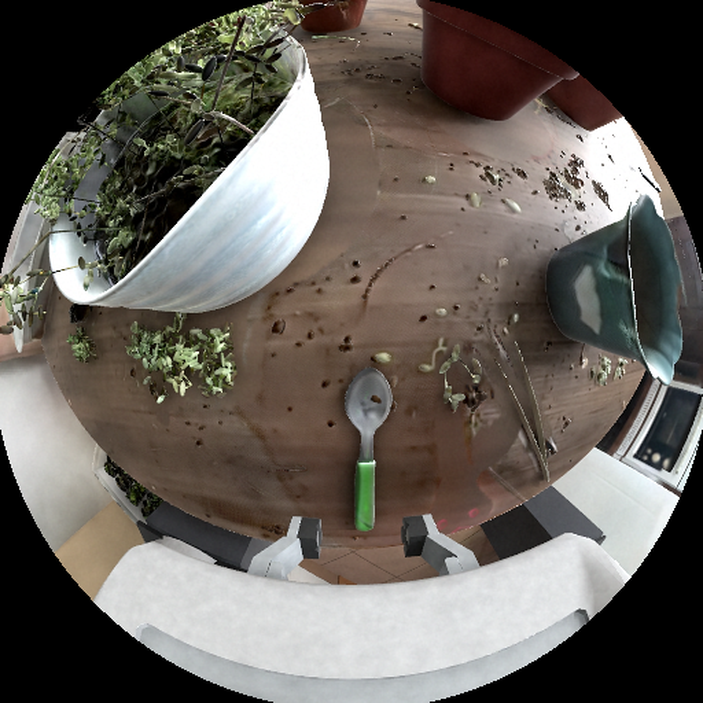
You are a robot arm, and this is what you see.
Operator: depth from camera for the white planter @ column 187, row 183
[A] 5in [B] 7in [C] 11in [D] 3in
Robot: [D]
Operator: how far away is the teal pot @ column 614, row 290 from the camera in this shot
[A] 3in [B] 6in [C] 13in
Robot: [A]
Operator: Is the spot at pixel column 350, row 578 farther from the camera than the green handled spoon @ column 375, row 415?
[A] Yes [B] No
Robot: [A]
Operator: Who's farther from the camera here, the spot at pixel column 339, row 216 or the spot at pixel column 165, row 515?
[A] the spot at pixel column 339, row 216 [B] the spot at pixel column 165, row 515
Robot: [B]
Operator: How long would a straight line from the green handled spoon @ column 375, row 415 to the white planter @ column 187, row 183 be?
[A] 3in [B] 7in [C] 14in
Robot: [B]
